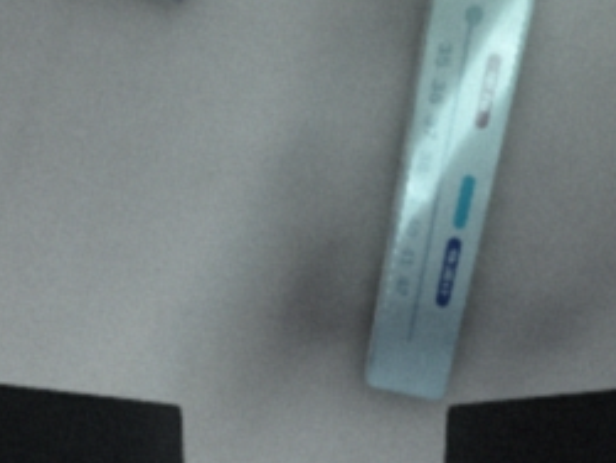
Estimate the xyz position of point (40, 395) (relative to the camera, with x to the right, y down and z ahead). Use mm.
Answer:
(-25, 16, 37)

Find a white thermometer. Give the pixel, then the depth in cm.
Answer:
[432,267], 15.1 cm

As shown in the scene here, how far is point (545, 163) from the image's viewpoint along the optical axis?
0.158 m

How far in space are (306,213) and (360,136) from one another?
32 mm

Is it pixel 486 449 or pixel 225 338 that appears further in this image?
pixel 225 338

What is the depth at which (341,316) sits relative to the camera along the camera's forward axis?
0.542ft

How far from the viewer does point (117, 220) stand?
0.174 metres

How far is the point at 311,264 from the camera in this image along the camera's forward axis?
16.6 cm

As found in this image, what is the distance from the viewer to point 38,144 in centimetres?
17.6

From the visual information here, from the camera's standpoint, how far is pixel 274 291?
6.60 inches

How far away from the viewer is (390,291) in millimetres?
153

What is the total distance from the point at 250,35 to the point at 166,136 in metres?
0.045

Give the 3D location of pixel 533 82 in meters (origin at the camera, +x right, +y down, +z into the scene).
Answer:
(0.073, -0.044, 0.158)

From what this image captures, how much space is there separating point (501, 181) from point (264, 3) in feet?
0.328

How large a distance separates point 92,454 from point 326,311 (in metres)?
0.126

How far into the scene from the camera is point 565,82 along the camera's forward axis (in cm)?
15.7

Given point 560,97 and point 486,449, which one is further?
point 560,97
